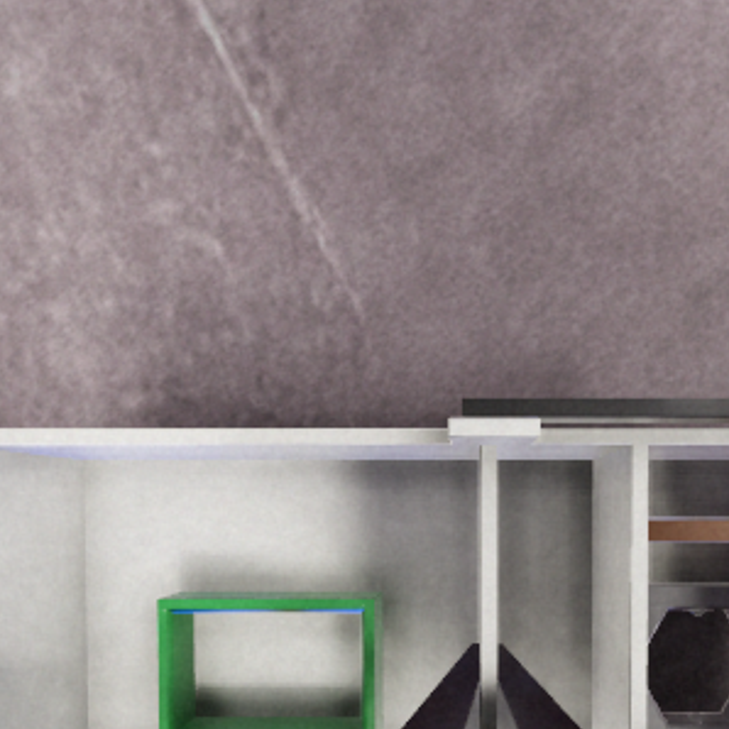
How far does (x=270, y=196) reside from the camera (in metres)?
0.20

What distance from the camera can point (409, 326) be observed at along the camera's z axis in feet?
0.61

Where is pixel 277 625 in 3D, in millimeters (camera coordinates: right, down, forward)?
(-19, 61, 143)

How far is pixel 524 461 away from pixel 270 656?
74mm

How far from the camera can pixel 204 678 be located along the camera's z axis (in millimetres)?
143

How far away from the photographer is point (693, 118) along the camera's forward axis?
18.3cm

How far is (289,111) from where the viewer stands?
0.20 meters

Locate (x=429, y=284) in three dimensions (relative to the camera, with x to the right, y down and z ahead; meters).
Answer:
(0.020, -0.019, 0.188)

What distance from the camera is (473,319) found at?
183mm

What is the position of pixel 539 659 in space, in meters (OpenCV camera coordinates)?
(0.040, 0.067, 0.131)

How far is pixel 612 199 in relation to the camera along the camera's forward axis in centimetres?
18.3

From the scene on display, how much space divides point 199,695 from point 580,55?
19.2cm

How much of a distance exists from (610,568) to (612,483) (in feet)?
0.06

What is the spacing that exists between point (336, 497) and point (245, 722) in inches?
2.13

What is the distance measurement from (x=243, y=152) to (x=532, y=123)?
7.9cm

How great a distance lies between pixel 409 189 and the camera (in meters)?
0.19

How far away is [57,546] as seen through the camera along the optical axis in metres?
0.14
